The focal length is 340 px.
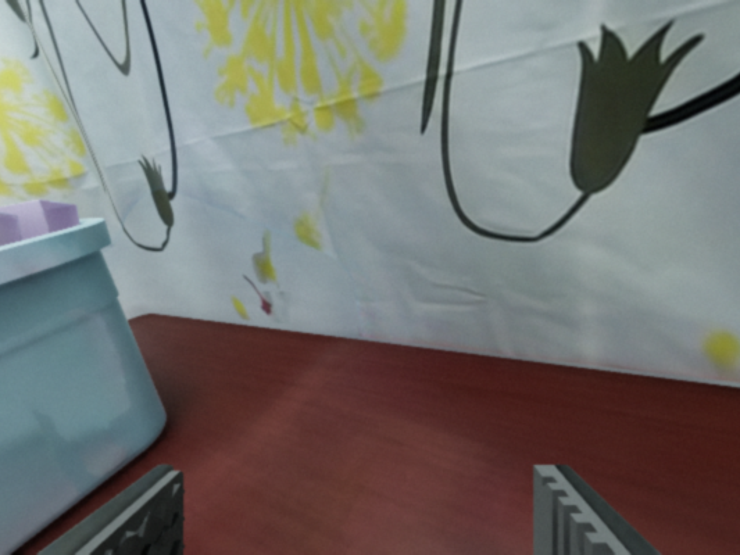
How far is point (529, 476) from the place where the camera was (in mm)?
250

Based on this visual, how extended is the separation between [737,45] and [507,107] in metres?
0.132

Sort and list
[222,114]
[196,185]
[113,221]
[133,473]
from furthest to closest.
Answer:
1. [113,221]
2. [196,185]
3. [222,114]
4. [133,473]

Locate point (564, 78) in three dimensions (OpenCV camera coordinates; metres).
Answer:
(0.146, -0.148, 0.247)

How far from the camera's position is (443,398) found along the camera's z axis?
340 mm

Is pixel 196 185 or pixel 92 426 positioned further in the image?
pixel 196 185

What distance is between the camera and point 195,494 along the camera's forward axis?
306mm

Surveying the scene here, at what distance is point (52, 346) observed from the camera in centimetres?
29.4

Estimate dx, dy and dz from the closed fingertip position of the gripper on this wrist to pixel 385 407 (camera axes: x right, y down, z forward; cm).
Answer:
(1.9, 8.3, 28.0)

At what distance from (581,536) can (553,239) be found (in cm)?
28.1

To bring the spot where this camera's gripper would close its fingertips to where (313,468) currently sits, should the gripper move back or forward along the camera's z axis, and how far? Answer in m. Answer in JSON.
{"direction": "forward", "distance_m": 0.234}

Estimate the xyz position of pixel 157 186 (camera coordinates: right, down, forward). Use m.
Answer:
(-0.325, -0.141, 0.559)

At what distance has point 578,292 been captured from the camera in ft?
0.985

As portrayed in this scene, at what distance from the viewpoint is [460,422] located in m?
0.309

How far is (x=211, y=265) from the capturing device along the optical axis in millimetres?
558

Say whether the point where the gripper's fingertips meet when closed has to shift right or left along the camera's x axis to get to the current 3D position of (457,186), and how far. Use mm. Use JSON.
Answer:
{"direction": "right", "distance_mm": 83}

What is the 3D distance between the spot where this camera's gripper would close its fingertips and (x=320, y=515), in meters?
0.236

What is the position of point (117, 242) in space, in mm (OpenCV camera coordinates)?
(-456, -64, 663)

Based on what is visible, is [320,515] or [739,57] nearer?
[739,57]

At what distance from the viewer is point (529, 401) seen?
312 millimetres

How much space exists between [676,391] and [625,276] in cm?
11.5

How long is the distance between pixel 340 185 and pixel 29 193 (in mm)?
558

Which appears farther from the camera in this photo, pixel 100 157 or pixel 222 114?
pixel 100 157

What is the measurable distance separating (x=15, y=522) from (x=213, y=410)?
0.157 metres

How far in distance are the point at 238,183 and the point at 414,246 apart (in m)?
0.249

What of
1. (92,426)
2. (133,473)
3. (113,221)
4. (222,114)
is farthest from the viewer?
(113,221)

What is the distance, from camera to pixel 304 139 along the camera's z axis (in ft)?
1.247
